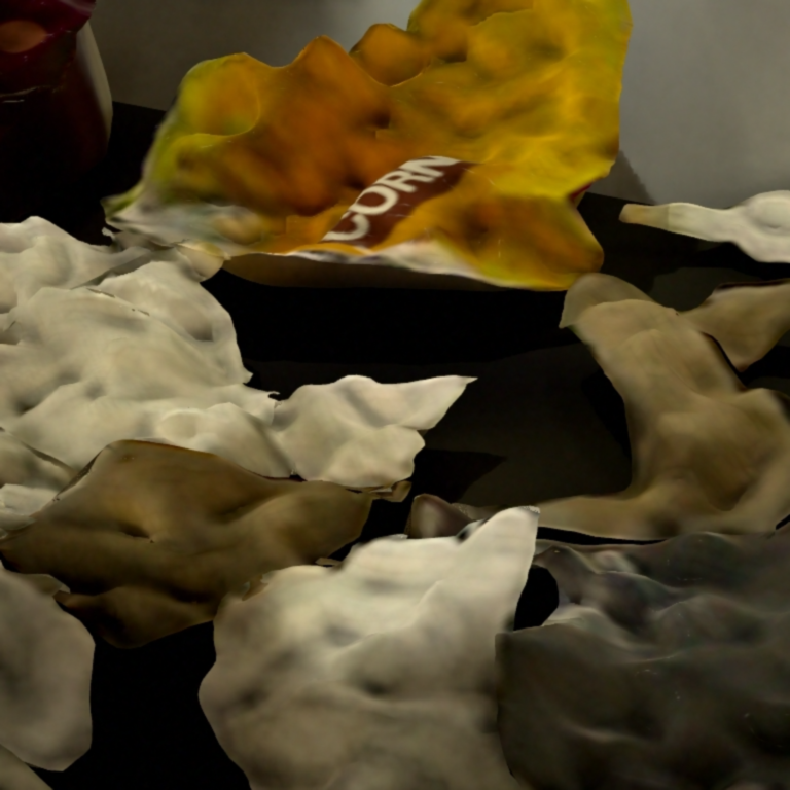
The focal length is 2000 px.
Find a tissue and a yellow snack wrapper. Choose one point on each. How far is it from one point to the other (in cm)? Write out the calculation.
Tissue: pixel (768, 232), depth ~ 49.5 cm
Yellow snack wrapper: pixel (488, 144), depth ~ 46.3 cm
Offset across the image ~ 7.3 cm
Depth offset = 49.5 - 46.3 = 3.2 cm
Total distance = sqrt(offset across the image**2 + depth offset**2) = sqrt(7.3**2 + 3.2**2) = 8.0 cm
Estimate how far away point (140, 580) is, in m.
0.323
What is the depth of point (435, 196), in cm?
43.1
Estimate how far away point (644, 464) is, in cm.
36.8
